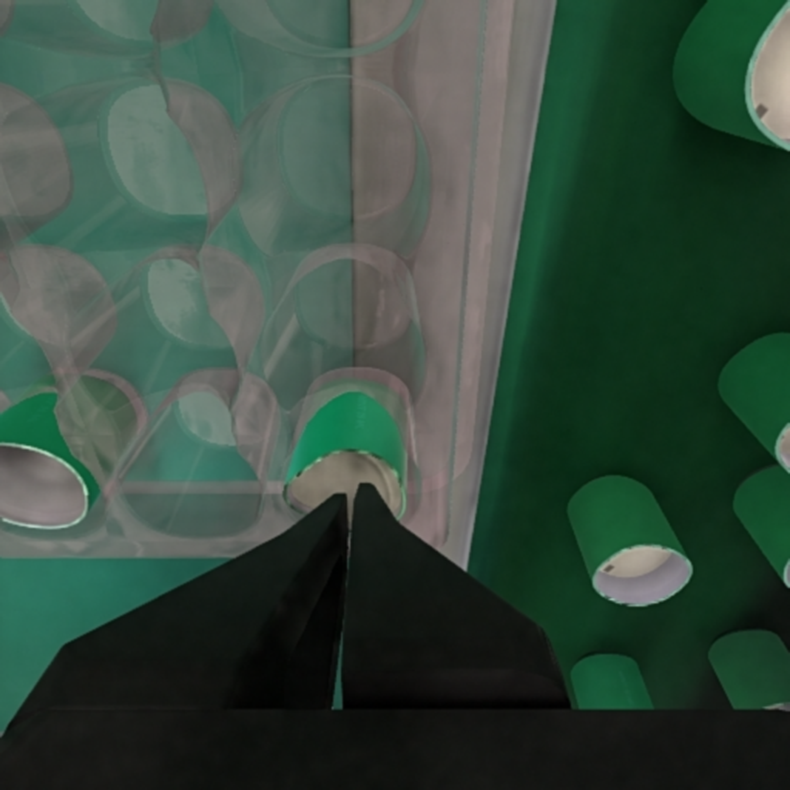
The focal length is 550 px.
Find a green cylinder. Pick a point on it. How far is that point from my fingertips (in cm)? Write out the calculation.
Where the fingertips would meet: pixel (354, 512), depth ~ 12.7 cm
Green cylinder: pixel (621, 540), depth ~ 17.0 cm
Ahead = object depth - fingertip depth = 17.0 - 12.7 = 4.3 cm
Right of the fingertips ~ 7.9 cm
Down from the fingertips ~ 1.8 cm
Total distance = sqrt(ahead**2 + right**2 + down**2) = sqrt(4.3**2 + 7.9**2 + 1.8**2) = 9.2 cm
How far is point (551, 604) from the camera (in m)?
0.240
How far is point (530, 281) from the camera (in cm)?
15.8
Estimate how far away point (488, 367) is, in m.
0.158
